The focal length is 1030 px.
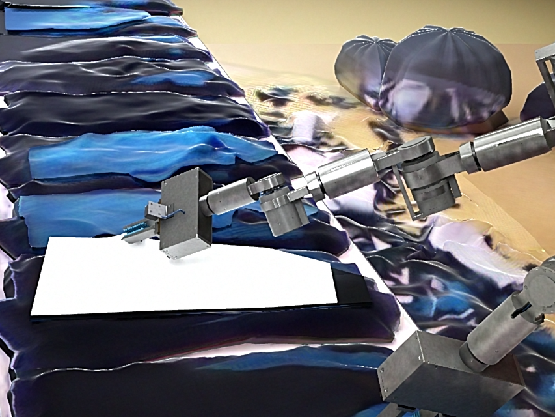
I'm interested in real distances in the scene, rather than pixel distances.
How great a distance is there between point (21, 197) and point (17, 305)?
0.43m

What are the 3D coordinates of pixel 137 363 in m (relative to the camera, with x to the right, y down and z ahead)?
(-0.217, 0.240, 1.595)

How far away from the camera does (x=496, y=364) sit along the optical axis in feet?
3.85

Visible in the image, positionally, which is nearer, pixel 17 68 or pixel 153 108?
pixel 153 108

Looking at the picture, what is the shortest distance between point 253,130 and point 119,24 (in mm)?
1131

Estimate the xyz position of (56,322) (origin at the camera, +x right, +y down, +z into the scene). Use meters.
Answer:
(-0.361, 0.186, 1.683)

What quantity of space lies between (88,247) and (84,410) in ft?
1.50

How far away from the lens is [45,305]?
1709 millimetres

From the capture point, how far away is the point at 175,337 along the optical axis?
5.563ft

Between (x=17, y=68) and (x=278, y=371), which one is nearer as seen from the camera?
(x=278, y=371)

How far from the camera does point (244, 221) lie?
2.08 meters

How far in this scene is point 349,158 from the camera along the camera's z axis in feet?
5.63

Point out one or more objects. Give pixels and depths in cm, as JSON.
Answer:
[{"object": "white paper", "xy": [128, 275], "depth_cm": 180.2}]

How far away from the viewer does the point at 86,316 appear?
1.70 m

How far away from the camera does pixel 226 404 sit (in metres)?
1.51

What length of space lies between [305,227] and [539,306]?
1042mm

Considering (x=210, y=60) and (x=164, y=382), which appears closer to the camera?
(x=164, y=382)

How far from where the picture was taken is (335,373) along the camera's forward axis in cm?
161.0
